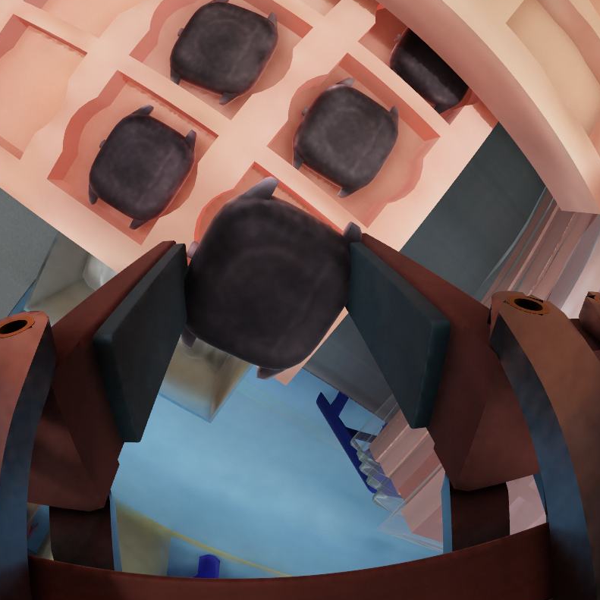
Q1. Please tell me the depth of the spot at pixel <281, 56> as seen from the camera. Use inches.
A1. Roughly 6 in from the viewpoint.

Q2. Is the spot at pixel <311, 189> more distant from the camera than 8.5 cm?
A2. yes

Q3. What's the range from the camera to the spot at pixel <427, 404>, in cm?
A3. About 5 cm.

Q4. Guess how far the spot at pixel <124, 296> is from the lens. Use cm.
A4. It's about 6 cm away.

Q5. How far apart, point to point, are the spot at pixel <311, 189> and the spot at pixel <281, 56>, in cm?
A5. 7 cm or so.

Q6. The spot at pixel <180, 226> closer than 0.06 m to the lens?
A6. no

